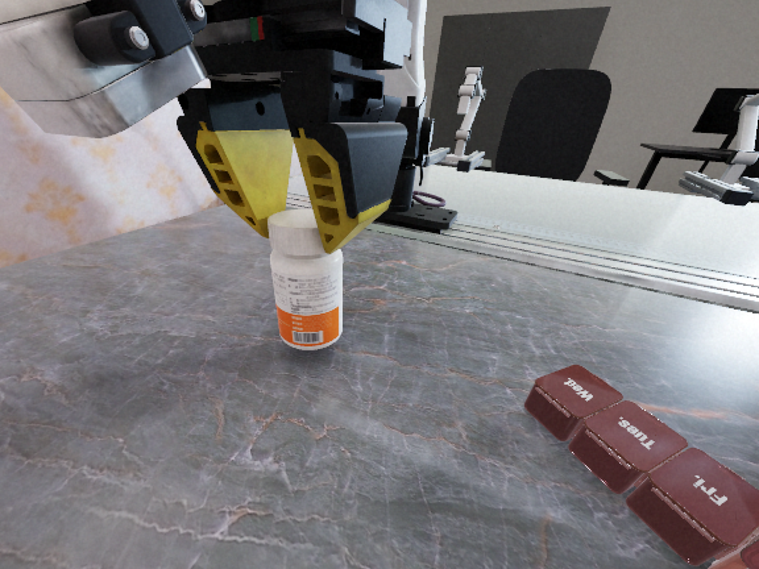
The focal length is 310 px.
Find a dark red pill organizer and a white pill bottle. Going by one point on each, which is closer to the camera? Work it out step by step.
Dark red pill organizer: at (672, 494), depth ≈ 12.3 cm
White pill bottle: at (302, 303), depth ≈ 18.1 cm
Comparison: 12.3 < 18.1
Answer: dark red pill organizer
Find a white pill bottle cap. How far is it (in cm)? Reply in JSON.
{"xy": [298, 225], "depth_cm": 16.3}
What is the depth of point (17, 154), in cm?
33.5
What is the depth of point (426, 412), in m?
0.18
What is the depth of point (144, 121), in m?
0.43
